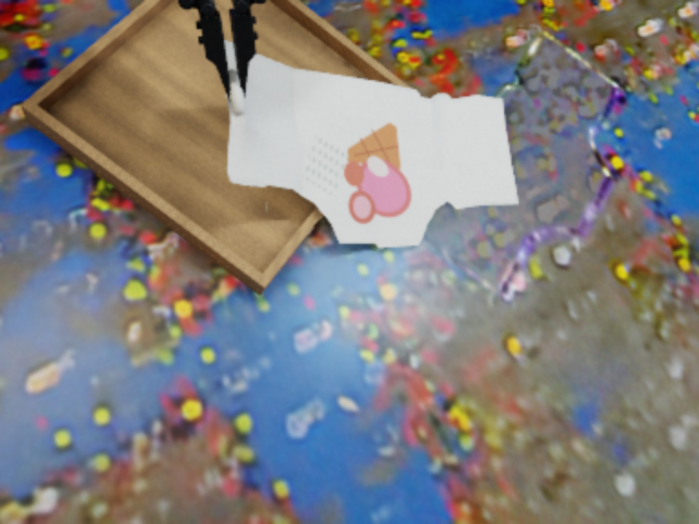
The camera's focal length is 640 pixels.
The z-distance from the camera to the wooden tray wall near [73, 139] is 498mm.
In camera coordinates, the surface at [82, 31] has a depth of 555mm.
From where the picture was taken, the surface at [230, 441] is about 486mm away.
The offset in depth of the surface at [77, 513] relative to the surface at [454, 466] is -79mm.
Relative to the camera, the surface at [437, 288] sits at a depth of 570mm.
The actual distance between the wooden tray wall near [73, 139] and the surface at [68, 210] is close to 55mm.
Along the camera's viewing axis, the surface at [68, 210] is 506mm out.
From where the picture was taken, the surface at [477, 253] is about 592mm away.
